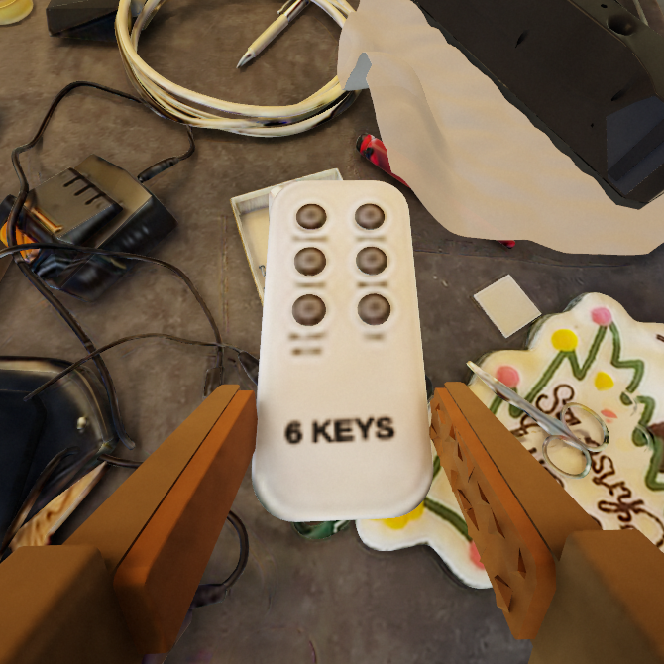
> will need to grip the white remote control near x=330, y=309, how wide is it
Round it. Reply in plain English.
0.04 m
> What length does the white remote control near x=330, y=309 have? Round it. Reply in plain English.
I'd put the white remote control near x=330, y=309 at 0.08 m.
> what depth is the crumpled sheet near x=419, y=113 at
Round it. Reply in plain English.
It's roughly 0.18 m from the lens.
